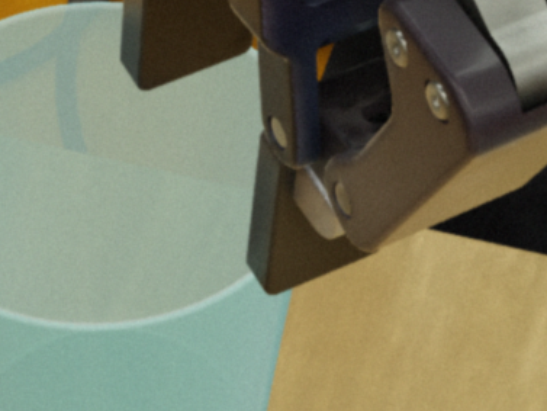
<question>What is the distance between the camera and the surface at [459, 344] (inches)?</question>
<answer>25.6</answer>
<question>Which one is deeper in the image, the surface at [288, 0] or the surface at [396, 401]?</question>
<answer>surface at [396, 401]</answer>
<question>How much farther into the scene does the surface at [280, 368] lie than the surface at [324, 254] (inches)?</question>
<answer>5.3</answer>
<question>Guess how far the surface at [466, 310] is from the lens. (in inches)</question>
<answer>25.8</answer>
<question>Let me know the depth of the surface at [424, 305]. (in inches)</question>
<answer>25.9</answer>
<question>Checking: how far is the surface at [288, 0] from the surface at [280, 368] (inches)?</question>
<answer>8.0</answer>
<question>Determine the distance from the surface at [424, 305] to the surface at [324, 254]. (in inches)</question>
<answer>5.8</answer>
